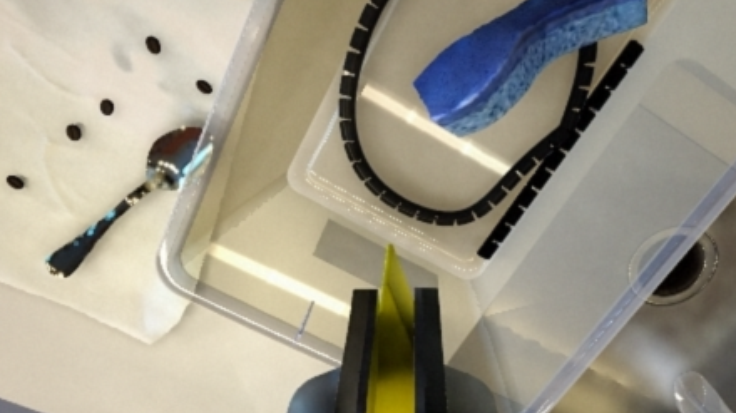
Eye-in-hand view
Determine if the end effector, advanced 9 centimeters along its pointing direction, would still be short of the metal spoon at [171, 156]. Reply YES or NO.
YES
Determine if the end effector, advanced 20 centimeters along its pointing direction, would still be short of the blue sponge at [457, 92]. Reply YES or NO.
NO
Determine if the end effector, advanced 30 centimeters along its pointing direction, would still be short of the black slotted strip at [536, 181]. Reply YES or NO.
NO
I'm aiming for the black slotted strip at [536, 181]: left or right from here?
Right, no doubt.
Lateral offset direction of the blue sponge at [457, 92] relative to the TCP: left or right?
Going by the photo, right.
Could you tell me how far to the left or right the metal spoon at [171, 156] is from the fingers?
About 15.6 centimeters left, I think.
